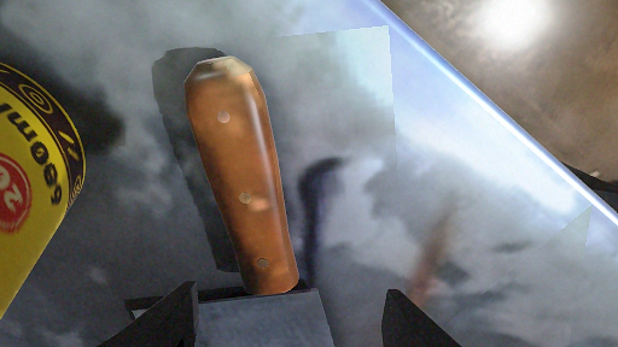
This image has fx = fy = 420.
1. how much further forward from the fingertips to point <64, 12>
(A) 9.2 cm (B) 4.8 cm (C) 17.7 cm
A
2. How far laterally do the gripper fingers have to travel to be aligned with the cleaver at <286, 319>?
0.7 cm to the left
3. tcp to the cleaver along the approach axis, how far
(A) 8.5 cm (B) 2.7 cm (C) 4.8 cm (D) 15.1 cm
A
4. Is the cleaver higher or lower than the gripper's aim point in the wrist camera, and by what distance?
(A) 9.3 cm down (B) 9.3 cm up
A
